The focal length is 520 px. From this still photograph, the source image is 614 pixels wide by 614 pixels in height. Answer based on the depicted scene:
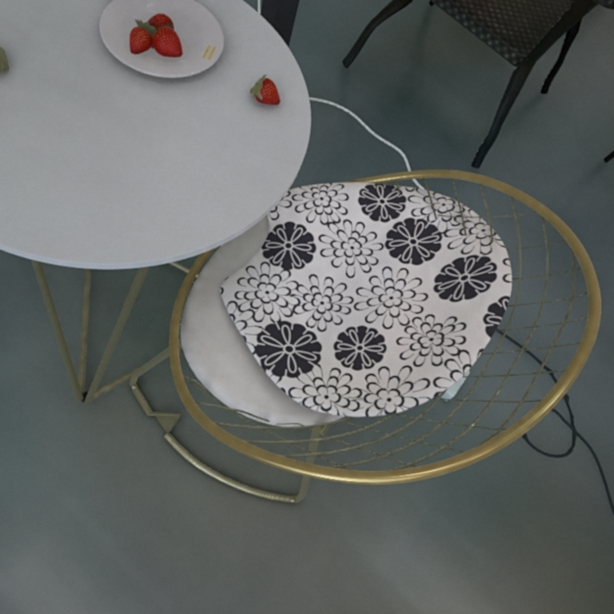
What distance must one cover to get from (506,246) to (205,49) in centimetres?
119.2

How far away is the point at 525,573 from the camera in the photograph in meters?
1.21

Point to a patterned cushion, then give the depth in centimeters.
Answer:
(340, 255), 82.8 centimeters

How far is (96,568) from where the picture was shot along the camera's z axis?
1019 mm

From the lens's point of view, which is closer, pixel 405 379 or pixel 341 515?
pixel 405 379

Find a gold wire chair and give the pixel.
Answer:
[241, 445]

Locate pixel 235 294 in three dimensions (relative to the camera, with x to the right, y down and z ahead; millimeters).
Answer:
(-107, -18, 775)

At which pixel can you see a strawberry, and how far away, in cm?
(145, 33), 65.4 cm

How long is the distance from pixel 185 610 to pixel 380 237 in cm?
81.6

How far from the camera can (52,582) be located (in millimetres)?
993

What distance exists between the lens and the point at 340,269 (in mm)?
820

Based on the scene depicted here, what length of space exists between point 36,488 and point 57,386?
0.21 m

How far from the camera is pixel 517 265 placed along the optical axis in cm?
158.4

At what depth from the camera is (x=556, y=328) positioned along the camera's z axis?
152.3cm

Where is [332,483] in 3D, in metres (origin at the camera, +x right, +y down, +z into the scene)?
(0.058, 0.404, 1.191)

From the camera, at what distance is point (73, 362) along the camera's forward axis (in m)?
1.17

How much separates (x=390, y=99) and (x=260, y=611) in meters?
1.53

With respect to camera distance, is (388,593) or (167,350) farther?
(388,593)

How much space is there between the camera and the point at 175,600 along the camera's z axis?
1.03 meters
